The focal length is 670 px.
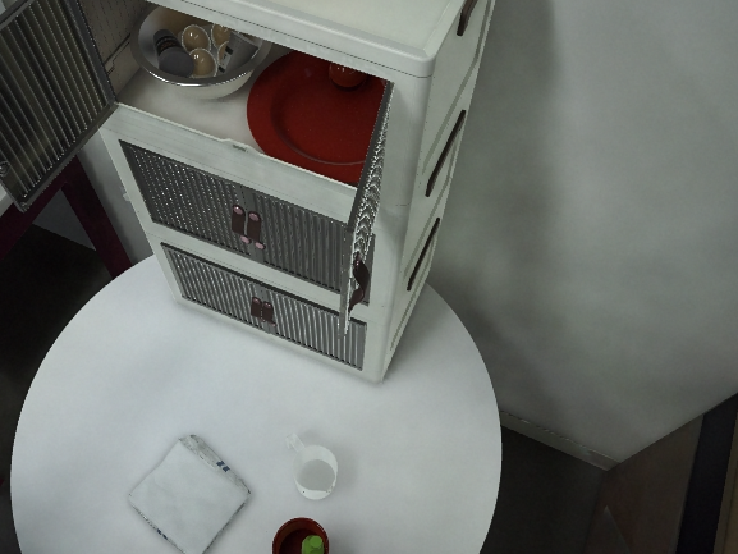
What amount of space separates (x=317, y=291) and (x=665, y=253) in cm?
60.4

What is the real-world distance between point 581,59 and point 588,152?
17.3 centimetres

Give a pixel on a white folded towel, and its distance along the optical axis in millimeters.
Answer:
(197,482), 1187 millimeters

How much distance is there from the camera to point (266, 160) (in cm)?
84.7

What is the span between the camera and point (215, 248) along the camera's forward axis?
1.099m

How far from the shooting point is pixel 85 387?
1287 millimetres

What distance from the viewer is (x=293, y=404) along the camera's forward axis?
50.73 inches

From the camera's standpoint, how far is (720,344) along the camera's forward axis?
129.9cm

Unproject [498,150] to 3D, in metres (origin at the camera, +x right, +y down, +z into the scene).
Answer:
(0.216, -0.212, 1.124)

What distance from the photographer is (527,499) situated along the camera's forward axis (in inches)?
76.57

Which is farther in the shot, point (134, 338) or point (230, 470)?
point (134, 338)

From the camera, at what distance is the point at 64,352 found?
132.0 centimetres

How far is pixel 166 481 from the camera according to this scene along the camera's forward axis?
3.896 feet

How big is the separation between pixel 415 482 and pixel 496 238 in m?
0.493

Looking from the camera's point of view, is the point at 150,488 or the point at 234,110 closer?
the point at 234,110

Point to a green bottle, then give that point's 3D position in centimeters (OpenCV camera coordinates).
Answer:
[314,552], at (-8.4, 41.9, 101.3)

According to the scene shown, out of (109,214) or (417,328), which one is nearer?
(417,328)

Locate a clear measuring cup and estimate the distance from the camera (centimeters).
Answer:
(320,467), 122.8 centimeters

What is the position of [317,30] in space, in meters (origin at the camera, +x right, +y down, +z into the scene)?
(-0.048, -0.230, 0.624)

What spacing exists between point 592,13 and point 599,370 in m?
0.929
